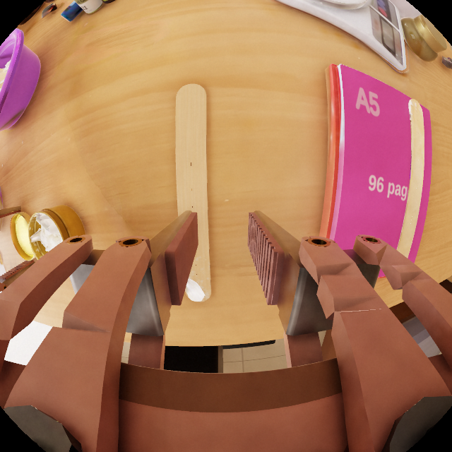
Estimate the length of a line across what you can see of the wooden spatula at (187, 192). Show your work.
Physical size ≈ 2.6 cm
Endpoints: (176, 193), (207, 192)
Apparent size = sqrt((207 - 176)^2 + (193 - 192)^2) = 31 px
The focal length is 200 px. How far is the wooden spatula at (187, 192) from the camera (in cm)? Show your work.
Distance from the camera = focal length * physical size / apparent size = 200 * 2.6 / 31 = 16.8 cm
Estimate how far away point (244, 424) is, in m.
0.012
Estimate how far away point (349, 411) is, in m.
0.010
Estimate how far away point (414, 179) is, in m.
0.138
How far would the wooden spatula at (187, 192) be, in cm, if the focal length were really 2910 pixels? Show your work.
Distance from the camera = focal length * physical size / apparent size = 2910 * 2.6 / 31 = 244.1 cm
